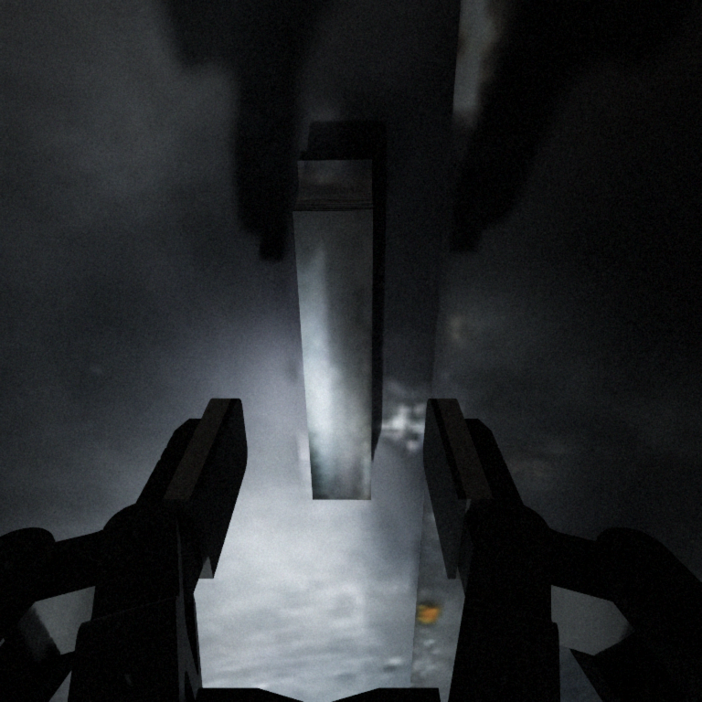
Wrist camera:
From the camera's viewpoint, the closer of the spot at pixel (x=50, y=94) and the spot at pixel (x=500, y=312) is the spot at pixel (x=50, y=94).
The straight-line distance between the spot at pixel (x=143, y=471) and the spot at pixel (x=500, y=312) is 14.3 centimetres.
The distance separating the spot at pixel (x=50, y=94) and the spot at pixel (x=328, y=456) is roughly 12.7 centimetres.
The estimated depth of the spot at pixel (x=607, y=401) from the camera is 17.4 centimetres.
